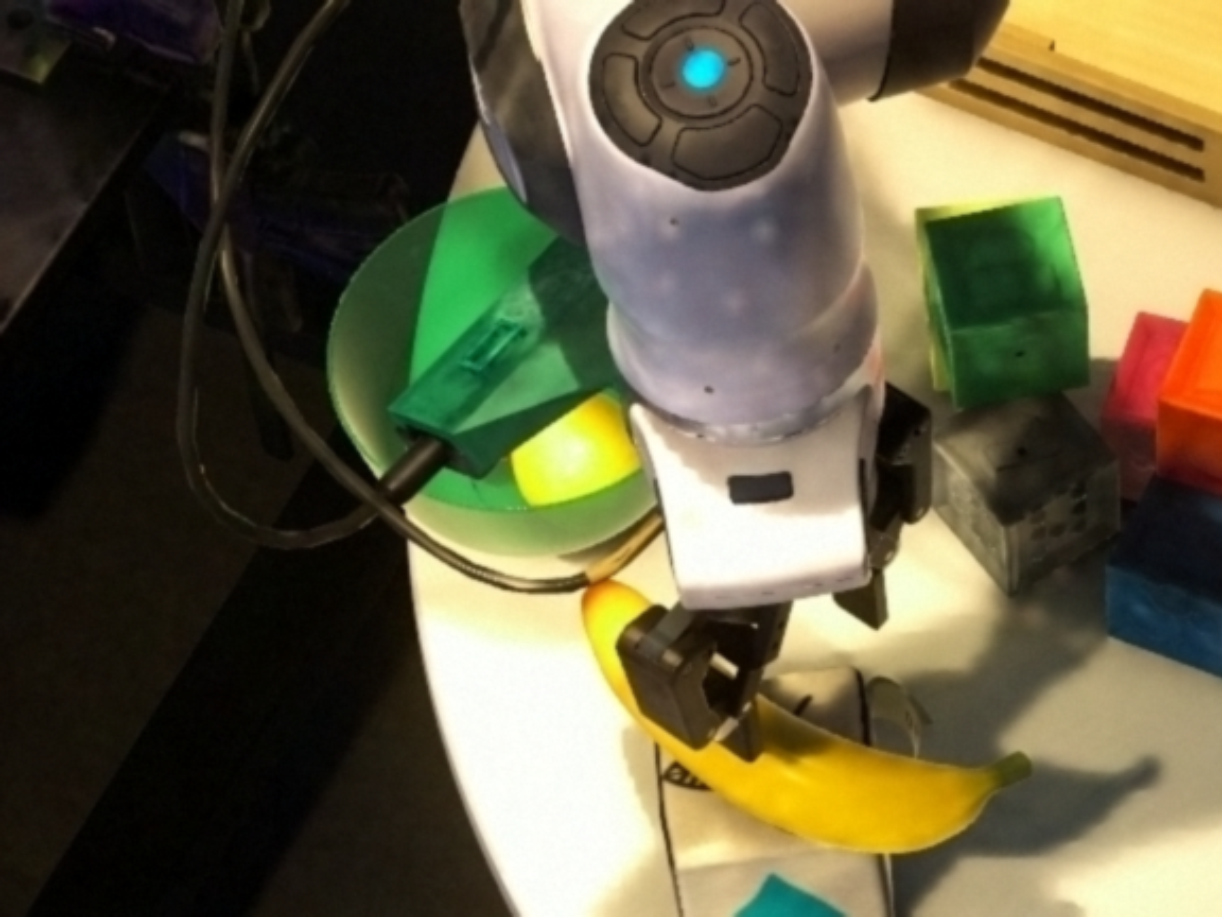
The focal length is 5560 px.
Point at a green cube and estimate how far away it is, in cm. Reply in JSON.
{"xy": [1034, 315], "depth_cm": 210.7}
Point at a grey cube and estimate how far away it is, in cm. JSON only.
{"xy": [1013, 480], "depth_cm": 213.5}
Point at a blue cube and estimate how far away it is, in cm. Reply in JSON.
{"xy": [1195, 584], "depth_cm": 210.3}
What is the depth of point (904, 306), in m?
2.245
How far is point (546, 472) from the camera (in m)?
2.153
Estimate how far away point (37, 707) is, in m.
3.038
